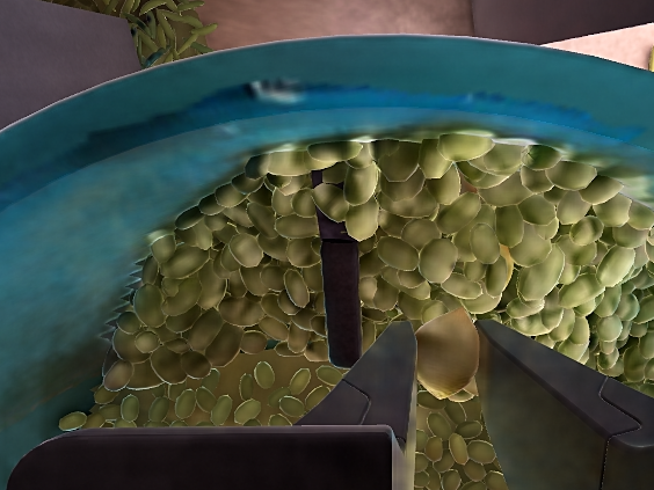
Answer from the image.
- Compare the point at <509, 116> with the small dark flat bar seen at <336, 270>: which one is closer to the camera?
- The point at <509, 116>.
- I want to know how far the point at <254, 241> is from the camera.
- Roughly 21.3 centimetres.
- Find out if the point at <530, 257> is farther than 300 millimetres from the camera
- No.
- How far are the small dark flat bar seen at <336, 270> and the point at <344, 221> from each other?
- Roughly 1.9 centimetres.
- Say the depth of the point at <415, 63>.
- Roughly 11.2 centimetres.
